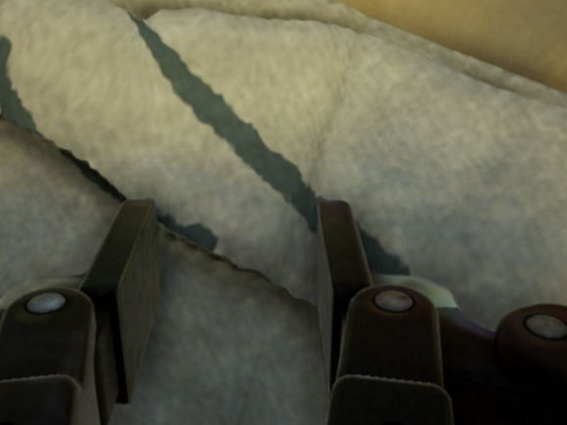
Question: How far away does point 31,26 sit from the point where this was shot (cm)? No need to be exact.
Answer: 15 centimeters

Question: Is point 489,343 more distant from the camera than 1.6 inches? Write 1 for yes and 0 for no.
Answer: 1

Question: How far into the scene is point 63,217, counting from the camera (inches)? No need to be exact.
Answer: 6 inches

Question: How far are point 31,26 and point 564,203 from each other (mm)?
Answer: 122 millimeters

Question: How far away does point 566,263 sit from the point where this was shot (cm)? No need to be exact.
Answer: 13 centimeters

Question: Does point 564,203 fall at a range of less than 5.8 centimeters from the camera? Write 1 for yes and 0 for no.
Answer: 0

